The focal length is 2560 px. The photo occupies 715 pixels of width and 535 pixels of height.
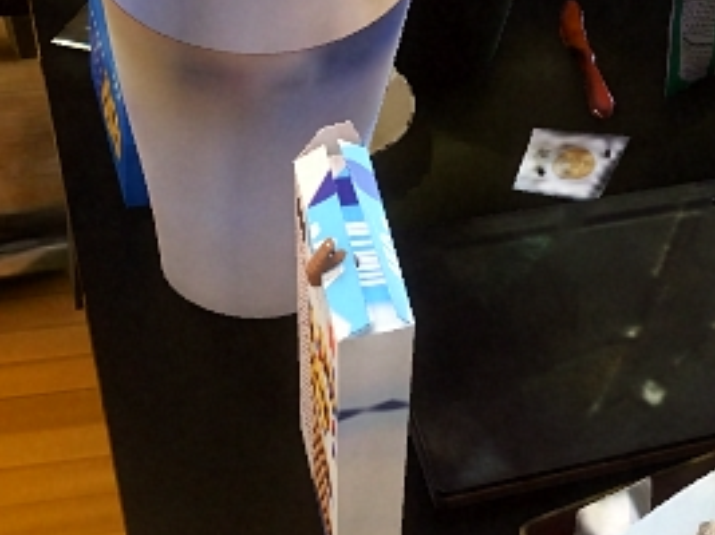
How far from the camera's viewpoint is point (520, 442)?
6.774ft

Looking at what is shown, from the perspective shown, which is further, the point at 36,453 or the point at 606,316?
the point at 36,453

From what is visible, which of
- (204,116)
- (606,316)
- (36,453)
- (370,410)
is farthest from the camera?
(36,453)

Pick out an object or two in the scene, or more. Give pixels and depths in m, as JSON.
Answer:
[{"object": "cereal box", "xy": [352, 314], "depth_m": 1.775}, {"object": "white bin", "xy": [295, 46], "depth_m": 2.180}]

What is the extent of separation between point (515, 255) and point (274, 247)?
0.232 metres

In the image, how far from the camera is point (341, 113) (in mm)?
2031

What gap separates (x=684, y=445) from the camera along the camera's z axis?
2080 mm

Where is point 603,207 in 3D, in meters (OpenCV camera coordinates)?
(0.219, -0.054, 2.272)

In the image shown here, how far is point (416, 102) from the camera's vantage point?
7.874ft

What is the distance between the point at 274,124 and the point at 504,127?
1.397ft

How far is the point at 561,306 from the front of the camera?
2.179m

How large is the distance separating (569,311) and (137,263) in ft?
1.232

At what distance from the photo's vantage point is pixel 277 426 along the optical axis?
2.099 m

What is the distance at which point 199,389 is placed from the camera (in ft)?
6.971

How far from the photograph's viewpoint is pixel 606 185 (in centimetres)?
232.9

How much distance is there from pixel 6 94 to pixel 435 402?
5.184 ft

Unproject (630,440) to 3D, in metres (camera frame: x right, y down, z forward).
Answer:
(0.221, 0.140, 2.072)

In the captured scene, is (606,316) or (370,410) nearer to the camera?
(370,410)
